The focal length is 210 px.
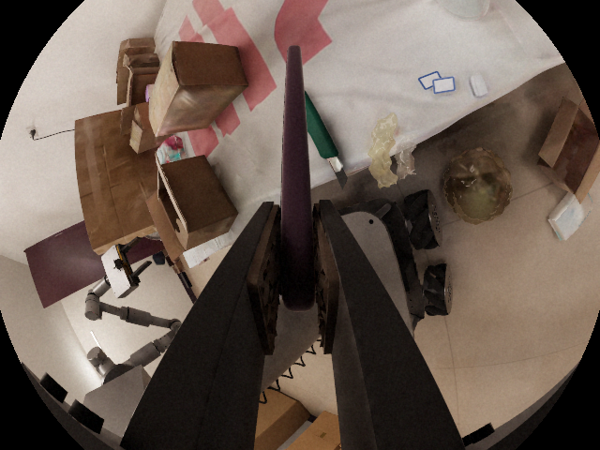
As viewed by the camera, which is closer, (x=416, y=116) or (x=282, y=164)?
(x=282, y=164)

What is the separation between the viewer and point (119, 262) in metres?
0.458

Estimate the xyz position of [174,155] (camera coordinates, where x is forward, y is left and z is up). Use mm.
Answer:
(602, 414, 231)

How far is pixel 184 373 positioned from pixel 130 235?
34.52 inches

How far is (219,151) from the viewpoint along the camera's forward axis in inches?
19.23

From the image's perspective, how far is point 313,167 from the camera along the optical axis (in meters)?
0.328

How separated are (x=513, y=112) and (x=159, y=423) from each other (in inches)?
32.20

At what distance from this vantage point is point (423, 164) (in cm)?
62.4

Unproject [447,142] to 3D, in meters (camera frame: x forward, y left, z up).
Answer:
(0.540, -0.473, 0.266)

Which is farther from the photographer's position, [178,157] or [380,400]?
[178,157]

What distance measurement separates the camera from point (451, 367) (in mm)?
747

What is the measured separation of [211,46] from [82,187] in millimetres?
730

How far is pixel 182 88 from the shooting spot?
0.861ft

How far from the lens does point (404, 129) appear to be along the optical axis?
0.720 ft

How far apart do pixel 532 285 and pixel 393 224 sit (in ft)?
2.087

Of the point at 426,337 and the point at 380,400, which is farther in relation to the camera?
the point at 426,337

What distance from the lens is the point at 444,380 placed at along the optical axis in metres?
0.787
